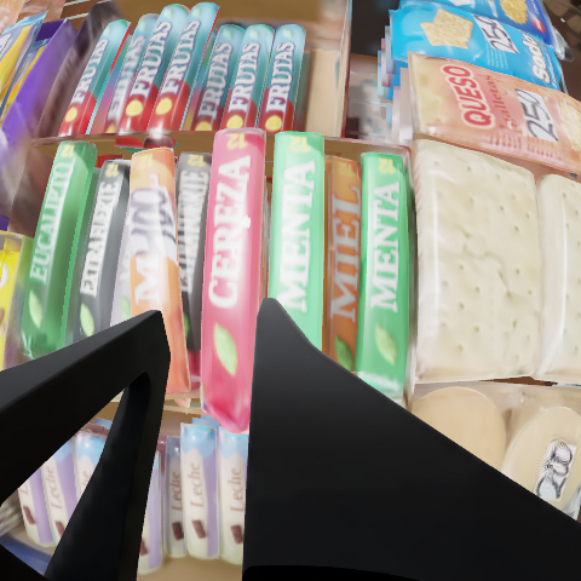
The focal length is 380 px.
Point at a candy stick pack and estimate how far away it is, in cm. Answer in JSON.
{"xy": [237, 236], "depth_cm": 11.8}
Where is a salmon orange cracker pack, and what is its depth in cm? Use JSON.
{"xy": [487, 116], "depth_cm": 14.4}
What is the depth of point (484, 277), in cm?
13.0
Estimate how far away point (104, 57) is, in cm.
16.7
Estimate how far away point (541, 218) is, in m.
0.148
